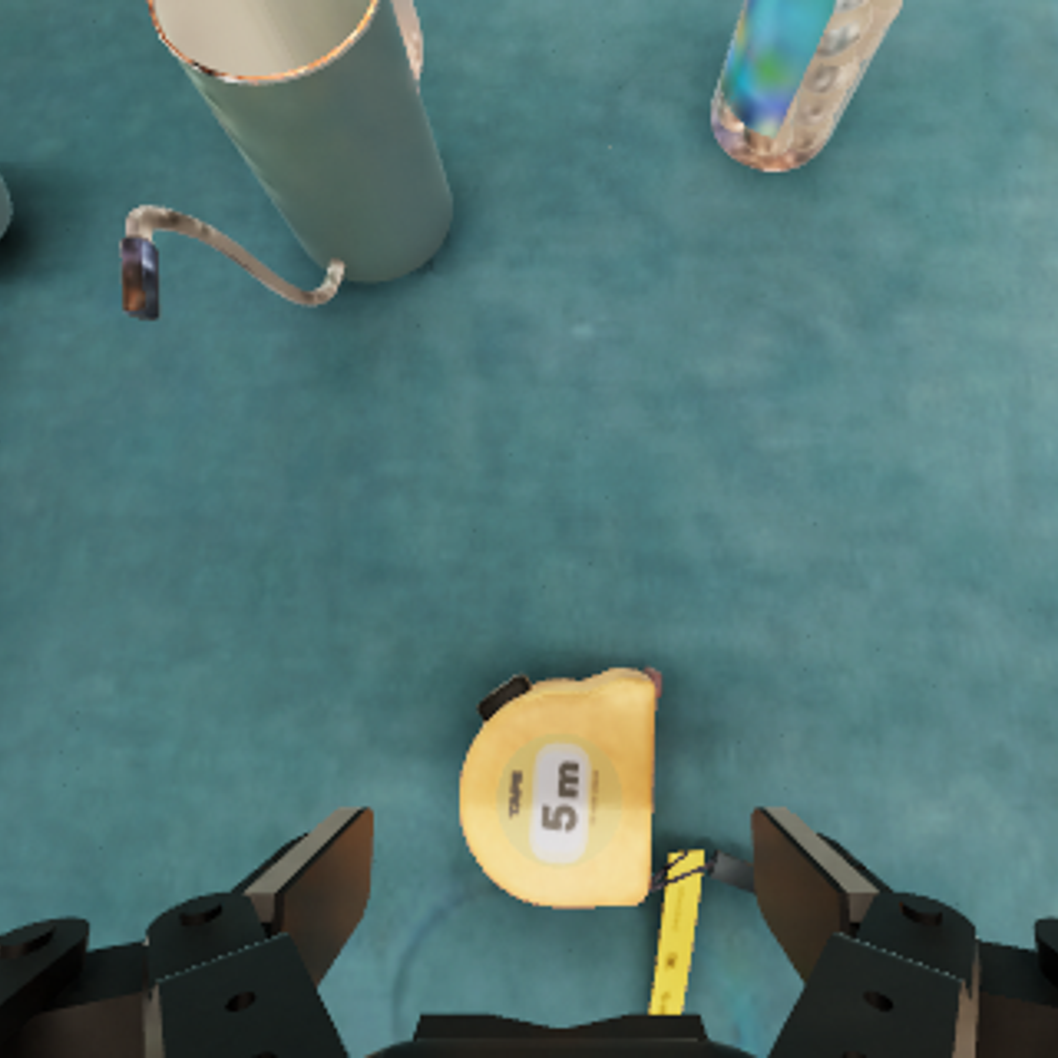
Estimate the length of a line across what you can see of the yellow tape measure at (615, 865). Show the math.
Real size ≈ 12.2 cm
Endpoints: (523, 674), (683, 1004)
Size in the image = sqrt((683 - 523)^2 + (1004 - 674)^2) = 367 px
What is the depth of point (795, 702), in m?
0.186
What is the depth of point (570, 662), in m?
0.188
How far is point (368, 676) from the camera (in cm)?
18.8
